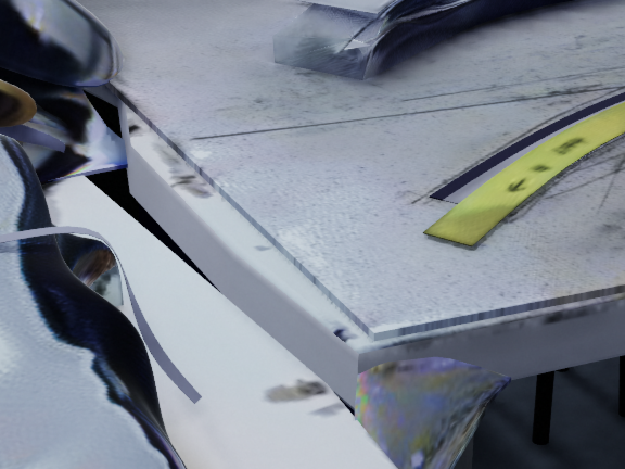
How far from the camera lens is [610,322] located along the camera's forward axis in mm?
1271

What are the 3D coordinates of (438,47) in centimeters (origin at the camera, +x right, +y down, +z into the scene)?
(10.2, -15.1, 165.5)

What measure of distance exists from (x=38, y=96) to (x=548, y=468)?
46.99 inches

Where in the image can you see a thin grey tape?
(156, 353)

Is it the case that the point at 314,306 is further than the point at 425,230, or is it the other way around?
the point at 425,230

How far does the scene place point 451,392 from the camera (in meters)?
1.22

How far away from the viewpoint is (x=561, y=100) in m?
1.55

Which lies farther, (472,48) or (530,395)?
(530,395)

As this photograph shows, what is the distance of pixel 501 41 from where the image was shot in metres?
1.67

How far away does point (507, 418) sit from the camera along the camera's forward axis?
267.0 cm

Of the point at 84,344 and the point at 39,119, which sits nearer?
the point at 84,344

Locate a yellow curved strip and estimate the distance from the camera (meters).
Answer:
(536, 167), 1.428 meters

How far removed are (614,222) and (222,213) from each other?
261mm

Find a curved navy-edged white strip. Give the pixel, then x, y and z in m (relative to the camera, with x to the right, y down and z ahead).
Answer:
(506, 156), at (0.137, -0.055, 1.448)

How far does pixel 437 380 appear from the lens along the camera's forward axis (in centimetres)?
122.0

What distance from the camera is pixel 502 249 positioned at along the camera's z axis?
1316mm

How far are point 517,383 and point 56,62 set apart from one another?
134.2cm

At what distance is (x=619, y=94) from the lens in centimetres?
156.1

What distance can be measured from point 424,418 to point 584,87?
1.488ft

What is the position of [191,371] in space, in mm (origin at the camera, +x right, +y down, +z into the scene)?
(-73, 83, 1233)
